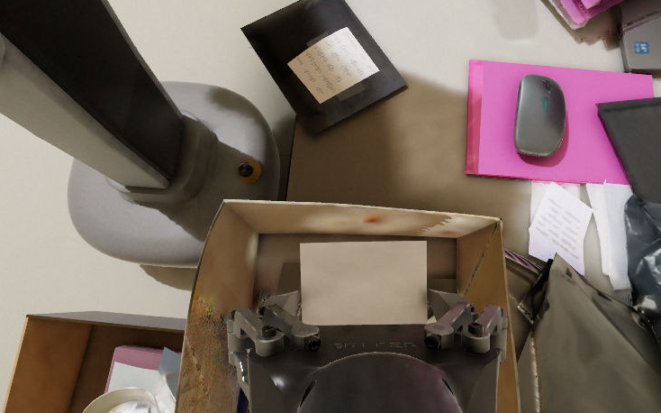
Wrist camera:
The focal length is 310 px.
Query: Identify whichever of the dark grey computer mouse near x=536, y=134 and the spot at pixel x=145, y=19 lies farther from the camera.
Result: The spot at pixel x=145, y=19 is further.
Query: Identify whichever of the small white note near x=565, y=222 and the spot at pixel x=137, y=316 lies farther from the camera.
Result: The spot at pixel x=137, y=316 is further.
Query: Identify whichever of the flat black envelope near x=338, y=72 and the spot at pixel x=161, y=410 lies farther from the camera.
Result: The spot at pixel x=161, y=410 is further.
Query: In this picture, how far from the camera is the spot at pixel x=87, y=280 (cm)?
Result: 110.9cm, roughly.
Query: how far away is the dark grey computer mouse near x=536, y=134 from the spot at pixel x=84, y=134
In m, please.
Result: Straight line: 0.665m.
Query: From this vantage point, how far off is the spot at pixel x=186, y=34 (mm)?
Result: Its depth is about 1367mm.
